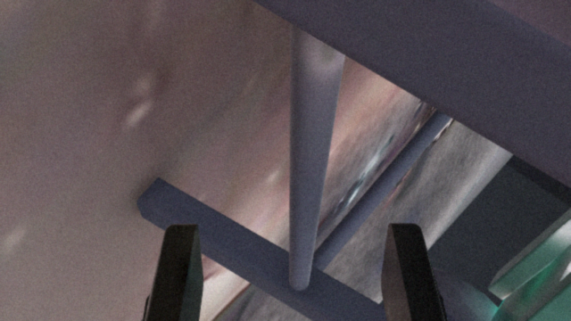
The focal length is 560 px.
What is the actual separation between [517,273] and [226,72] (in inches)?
58.75

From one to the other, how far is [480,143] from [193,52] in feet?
5.465

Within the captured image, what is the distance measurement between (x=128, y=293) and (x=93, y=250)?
2.88 inches

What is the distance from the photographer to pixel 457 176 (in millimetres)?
1760

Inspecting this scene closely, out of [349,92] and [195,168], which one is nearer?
[195,168]

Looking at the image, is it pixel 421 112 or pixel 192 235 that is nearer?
pixel 192 235

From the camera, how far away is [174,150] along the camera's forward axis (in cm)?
25.1

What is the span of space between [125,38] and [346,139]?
33.4 centimetres

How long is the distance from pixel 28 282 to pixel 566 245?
1.382 meters

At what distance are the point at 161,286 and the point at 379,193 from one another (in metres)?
0.151

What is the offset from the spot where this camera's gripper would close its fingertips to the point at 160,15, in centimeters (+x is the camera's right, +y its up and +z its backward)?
(-4.3, 6.9, -5.0)

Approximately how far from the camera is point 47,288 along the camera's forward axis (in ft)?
0.779

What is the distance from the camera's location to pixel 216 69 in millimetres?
236

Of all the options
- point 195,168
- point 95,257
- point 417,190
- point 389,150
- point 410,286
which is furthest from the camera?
point 417,190

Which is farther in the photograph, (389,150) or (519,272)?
(519,272)

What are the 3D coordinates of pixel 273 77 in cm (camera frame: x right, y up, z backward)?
(-0.6, 4.3, -28.7)

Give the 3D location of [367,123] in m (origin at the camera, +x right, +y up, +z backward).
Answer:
(0.076, 0.034, -0.520)

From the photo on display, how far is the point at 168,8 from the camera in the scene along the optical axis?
0.186 metres

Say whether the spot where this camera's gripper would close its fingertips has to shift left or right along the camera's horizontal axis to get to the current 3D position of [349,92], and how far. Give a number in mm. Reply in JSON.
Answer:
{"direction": "right", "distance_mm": 45}

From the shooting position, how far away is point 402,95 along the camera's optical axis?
57.2cm

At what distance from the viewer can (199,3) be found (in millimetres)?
198

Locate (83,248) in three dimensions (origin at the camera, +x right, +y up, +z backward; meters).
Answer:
(-0.087, -0.038, -0.240)

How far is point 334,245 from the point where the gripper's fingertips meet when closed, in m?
0.103

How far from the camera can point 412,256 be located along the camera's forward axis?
4.62 inches

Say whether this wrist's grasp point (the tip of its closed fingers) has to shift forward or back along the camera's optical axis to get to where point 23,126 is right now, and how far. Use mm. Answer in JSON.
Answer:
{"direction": "forward", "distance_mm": 31}

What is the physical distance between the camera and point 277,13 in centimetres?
6.2

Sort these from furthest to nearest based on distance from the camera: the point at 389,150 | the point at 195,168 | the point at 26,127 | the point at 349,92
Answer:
the point at 389,150 > the point at 349,92 > the point at 195,168 > the point at 26,127
